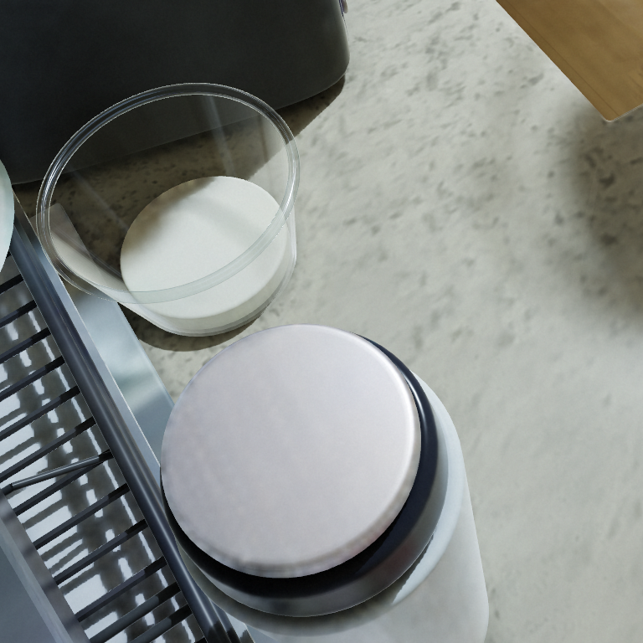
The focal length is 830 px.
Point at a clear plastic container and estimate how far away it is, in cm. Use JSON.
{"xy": [195, 173], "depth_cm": 48.6}
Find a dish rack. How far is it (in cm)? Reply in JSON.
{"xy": [58, 315], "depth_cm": 35.3}
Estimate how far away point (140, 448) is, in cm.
35.2
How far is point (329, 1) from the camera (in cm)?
47.2
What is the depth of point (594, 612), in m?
0.36
